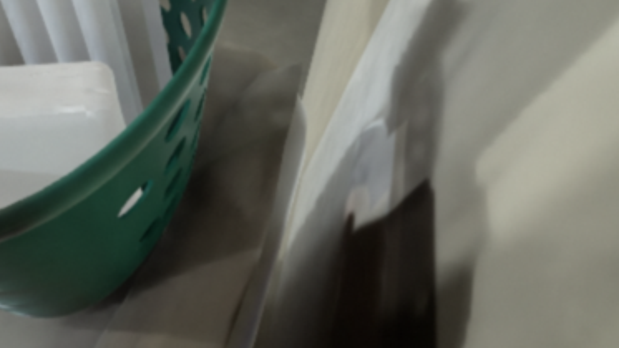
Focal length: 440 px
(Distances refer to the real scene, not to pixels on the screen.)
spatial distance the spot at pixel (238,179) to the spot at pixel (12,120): 10.5 cm
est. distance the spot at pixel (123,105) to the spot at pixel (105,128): 4.8 cm
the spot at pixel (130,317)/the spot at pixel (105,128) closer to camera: the spot at pixel (105,128)
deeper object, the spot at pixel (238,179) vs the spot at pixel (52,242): the spot at pixel (238,179)
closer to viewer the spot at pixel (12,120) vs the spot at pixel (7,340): the spot at pixel (12,120)
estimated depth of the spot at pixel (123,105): 16.7 cm
